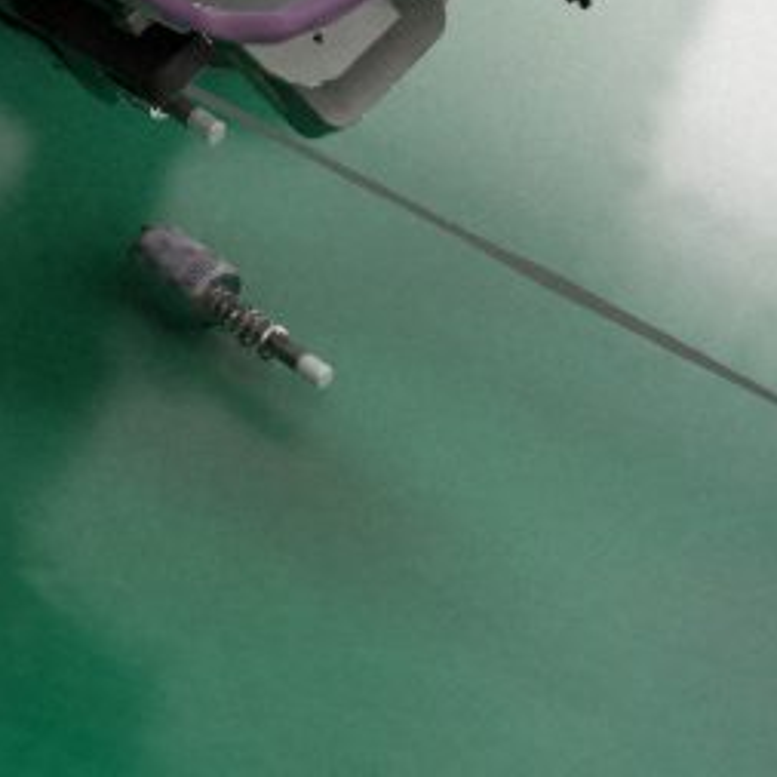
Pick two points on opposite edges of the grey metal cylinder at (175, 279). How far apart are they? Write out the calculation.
Real span ≈ 2.3 cm
Edge pixels: (158, 303), (200, 246)
Span in the image = √((200 − 158)² + (303 − 246)²) = 71 px
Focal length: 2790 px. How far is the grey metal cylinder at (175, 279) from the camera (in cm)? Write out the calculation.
Distance = focal length × real span ÷ span in the image = 2790 × 2.3 ÷ 71 = 90.4 cm
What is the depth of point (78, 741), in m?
0.623
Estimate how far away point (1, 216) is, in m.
0.925
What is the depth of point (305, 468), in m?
0.824
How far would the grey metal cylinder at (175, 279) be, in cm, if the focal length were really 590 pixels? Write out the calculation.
Distance = focal length × real span ÷ span in the image = 590 × 2.3 ÷ 71 = 19.1 cm
